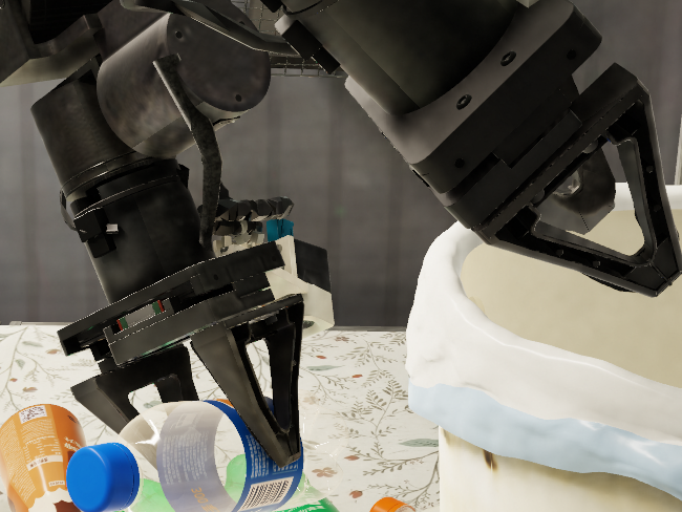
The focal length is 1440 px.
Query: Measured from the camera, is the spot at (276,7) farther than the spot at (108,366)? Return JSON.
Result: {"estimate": false}
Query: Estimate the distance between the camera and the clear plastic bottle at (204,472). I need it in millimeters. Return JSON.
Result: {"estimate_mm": 644}
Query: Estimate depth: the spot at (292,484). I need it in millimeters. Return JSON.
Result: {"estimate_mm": 696}
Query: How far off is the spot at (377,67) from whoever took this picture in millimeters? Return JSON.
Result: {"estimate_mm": 437}
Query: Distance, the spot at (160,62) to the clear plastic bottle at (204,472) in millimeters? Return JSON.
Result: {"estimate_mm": 182}
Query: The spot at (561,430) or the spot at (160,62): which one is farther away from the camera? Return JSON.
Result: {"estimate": "spot at (160,62)"}
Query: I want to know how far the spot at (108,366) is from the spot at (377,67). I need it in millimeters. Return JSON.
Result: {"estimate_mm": 330}
